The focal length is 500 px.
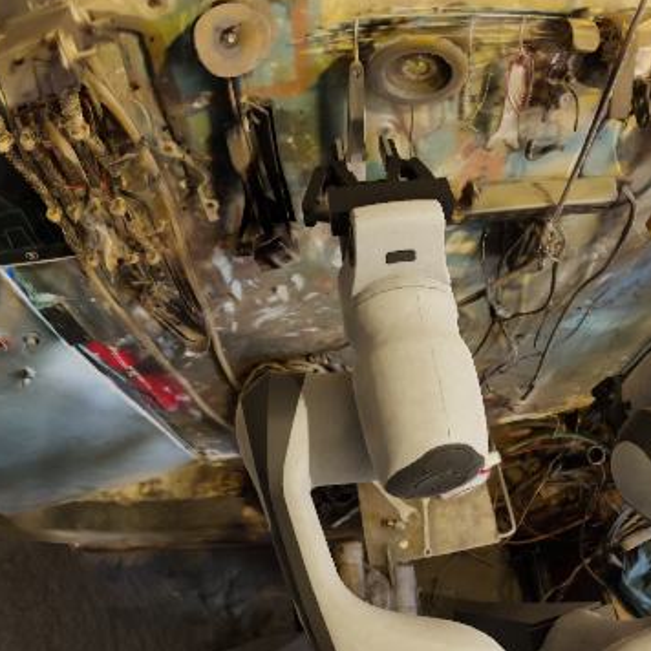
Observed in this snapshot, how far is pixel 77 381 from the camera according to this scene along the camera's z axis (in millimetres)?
1038

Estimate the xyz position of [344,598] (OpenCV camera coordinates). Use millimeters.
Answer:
(8, 191, 313)

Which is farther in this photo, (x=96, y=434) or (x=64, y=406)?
(x=96, y=434)

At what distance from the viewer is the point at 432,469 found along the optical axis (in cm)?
29.6

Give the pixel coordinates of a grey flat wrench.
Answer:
[357, 123]

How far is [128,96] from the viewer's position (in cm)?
45.4

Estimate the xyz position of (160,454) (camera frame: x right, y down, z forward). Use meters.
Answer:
(-0.536, 0.418, 1.521)

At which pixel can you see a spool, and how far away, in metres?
(253, 37), 0.412 metres

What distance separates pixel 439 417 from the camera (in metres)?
0.295

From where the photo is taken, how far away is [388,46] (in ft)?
1.383

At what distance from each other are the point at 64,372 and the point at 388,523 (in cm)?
77.2

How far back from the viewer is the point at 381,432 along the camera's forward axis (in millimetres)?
309

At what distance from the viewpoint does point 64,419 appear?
1153mm

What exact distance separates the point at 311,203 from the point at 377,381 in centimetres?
19.0

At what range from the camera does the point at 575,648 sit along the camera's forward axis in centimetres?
61.0

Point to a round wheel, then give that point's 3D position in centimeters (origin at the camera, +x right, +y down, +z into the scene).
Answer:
[388,64], at (5.9, -26.4, 45.5)

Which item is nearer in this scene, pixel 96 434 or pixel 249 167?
pixel 249 167

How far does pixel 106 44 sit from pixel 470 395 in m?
0.449

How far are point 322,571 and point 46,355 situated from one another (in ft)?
2.736

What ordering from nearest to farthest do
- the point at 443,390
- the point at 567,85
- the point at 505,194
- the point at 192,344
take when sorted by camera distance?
1. the point at 443,390
2. the point at 567,85
3. the point at 505,194
4. the point at 192,344
